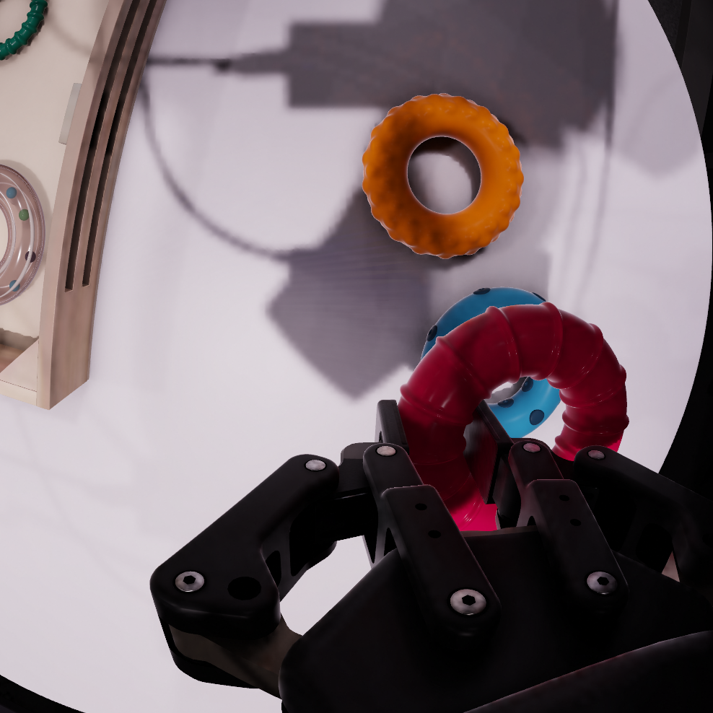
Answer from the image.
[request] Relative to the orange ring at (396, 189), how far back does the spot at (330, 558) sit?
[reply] The spot at (330, 558) sits 3.3in further back.
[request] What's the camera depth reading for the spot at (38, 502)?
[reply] The depth is 10.8in.
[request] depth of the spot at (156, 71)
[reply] 8.3in.
